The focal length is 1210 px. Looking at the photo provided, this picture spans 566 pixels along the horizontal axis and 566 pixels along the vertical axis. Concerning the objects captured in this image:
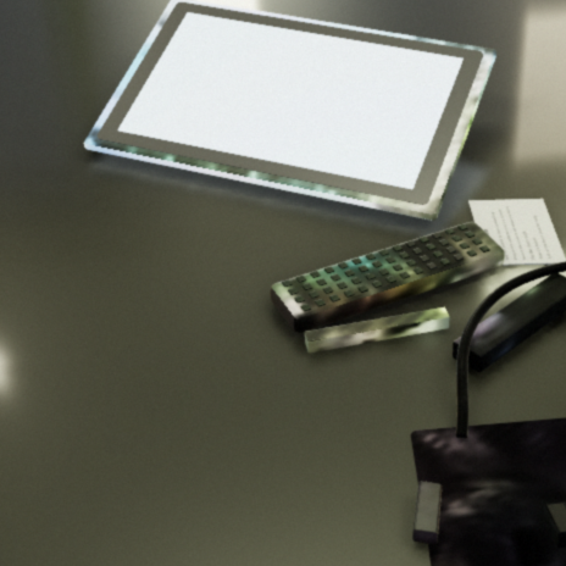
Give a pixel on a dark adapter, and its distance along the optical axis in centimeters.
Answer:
(500, 327), 76.1 centimeters

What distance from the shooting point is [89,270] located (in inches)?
33.81

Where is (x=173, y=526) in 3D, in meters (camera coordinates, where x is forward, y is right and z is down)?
(0.660, -0.060, 0.133)

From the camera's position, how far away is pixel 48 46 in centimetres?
114.5

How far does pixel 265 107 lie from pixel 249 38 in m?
0.088

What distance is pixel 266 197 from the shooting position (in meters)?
0.924

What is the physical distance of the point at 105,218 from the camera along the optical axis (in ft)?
2.986

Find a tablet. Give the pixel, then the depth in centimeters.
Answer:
(266, 71), 99.6 centimeters

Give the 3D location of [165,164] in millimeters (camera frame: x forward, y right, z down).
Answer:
(951, -89, -90)

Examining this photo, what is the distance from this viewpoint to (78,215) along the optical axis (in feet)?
3.005

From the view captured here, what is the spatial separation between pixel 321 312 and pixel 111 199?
228mm

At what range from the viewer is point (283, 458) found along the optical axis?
69.8cm

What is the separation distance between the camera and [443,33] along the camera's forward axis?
44.75 inches

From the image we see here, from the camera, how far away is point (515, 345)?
0.763 m
